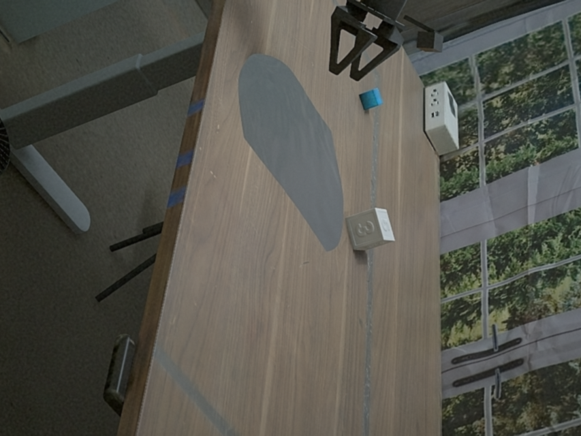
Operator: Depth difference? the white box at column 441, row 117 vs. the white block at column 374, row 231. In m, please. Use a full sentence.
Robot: Relative to the white block at column 374, row 231, the white box at column 441, row 117 is further back by 0.58 meters.
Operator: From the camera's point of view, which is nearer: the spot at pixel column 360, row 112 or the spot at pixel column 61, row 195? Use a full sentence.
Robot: Of the spot at pixel column 360, row 112 and the spot at pixel column 61, row 195, the camera is closer to the spot at pixel column 360, row 112.
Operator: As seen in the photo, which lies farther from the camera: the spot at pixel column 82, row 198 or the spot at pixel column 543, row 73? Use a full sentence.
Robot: Between the spot at pixel column 543, row 73 and the spot at pixel column 82, row 198, the one that lies farther from the camera is the spot at pixel column 82, row 198.
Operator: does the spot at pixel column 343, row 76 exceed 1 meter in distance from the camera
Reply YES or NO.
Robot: YES
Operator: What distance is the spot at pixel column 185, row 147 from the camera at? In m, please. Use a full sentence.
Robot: The depth of the spot at pixel column 185, row 147 is 1.59 meters.
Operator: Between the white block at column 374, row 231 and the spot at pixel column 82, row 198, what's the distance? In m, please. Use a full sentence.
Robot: The white block at column 374, row 231 and the spot at pixel column 82, row 198 sit about 1.23 meters from each other.
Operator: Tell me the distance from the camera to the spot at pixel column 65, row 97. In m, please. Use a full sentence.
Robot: Along the camera's viewing axis, the spot at pixel column 65, row 97 is 2.66 meters out.
